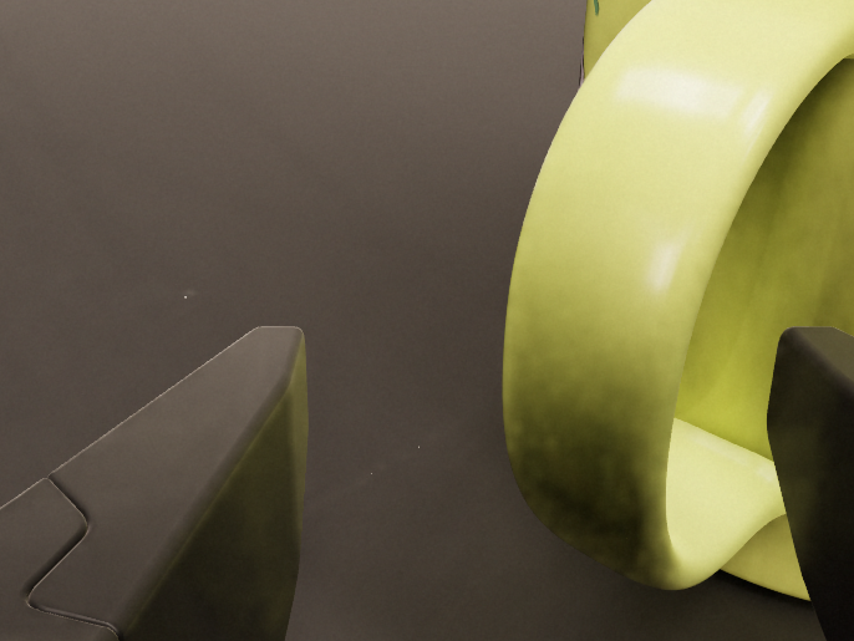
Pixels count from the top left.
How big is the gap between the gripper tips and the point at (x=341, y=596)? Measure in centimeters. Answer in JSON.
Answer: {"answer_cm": 6.1}
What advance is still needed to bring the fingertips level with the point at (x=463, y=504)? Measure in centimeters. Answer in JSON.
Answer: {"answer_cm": 4.8}
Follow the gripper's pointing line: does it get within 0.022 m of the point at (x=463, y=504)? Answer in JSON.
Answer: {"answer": false}
